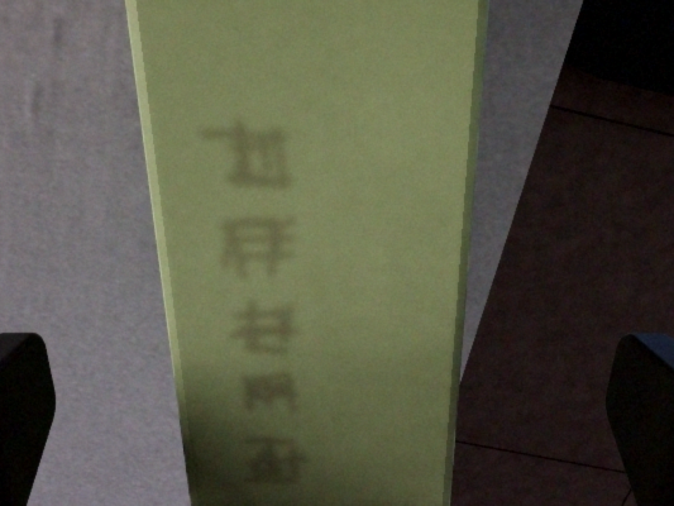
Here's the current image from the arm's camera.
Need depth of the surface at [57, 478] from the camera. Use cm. approximately 27.7 cm
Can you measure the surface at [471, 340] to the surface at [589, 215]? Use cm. approximately 86.9 cm
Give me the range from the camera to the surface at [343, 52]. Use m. approximately 0.058 m
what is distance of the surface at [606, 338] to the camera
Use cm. approximately 114.6 cm
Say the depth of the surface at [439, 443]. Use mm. approximately 76 mm
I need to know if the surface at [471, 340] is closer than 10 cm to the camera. no
